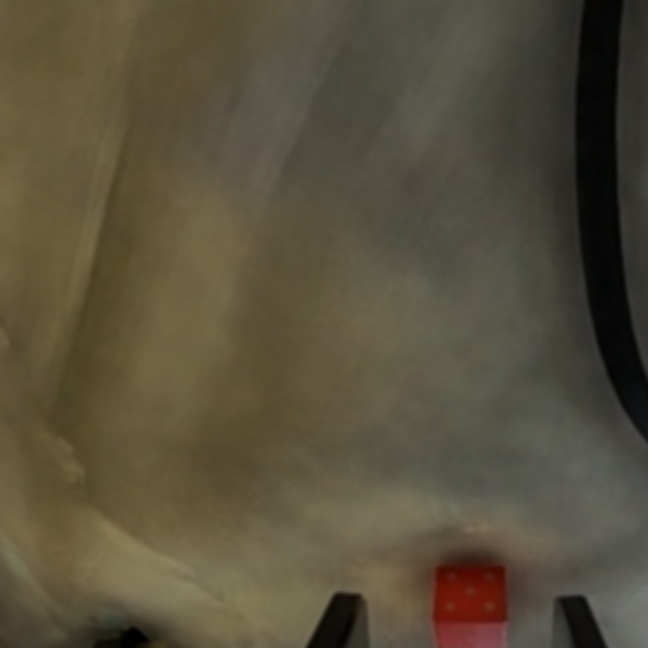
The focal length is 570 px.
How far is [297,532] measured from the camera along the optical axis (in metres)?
0.119

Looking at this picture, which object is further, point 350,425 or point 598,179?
point 350,425

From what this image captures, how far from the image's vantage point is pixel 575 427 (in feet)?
0.279

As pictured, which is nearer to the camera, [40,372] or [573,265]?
[573,265]

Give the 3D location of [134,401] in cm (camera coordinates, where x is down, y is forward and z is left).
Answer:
(1.6, 11.0, 3.8)

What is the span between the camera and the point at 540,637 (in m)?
0.130

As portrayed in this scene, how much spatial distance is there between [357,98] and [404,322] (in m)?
0.033

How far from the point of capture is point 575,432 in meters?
0.086

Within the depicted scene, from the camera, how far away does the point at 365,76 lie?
7.4cm

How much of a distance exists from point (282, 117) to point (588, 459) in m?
0.075

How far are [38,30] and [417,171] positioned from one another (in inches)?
3.00

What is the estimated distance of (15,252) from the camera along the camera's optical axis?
0.362 ft

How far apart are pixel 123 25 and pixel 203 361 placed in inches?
2.31

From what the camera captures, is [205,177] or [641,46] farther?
[205,177]

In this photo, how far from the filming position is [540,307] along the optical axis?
0.076m

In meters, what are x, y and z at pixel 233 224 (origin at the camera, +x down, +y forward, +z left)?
(-0.015, 0.089, 0.015)

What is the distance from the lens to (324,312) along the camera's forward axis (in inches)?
3.46
